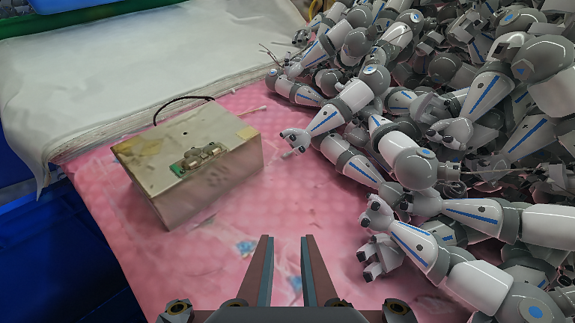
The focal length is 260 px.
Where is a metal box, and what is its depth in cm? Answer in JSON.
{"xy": [218, 142], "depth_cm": 26.6}
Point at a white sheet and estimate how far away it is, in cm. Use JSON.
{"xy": [138, 122], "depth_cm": 36.9}
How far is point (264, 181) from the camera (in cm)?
29.9
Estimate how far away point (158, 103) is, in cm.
38.0
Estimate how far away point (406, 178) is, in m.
0.214
